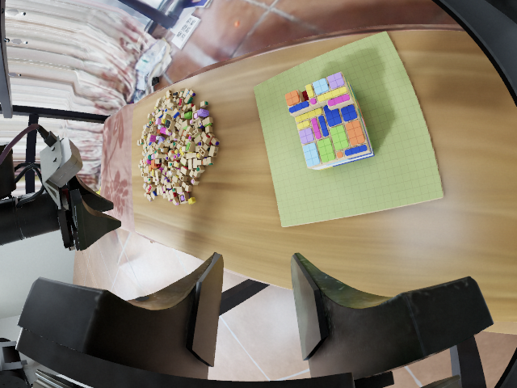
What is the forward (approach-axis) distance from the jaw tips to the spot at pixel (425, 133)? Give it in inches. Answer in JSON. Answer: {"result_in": 4.0}
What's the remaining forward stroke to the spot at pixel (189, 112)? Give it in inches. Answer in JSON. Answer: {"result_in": 11.6}
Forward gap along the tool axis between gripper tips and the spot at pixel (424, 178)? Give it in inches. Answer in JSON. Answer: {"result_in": 3.0}
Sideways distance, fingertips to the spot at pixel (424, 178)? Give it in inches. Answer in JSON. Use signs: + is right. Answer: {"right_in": 6.6}
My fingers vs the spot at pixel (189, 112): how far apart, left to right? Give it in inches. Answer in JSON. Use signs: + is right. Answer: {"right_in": -4.3}
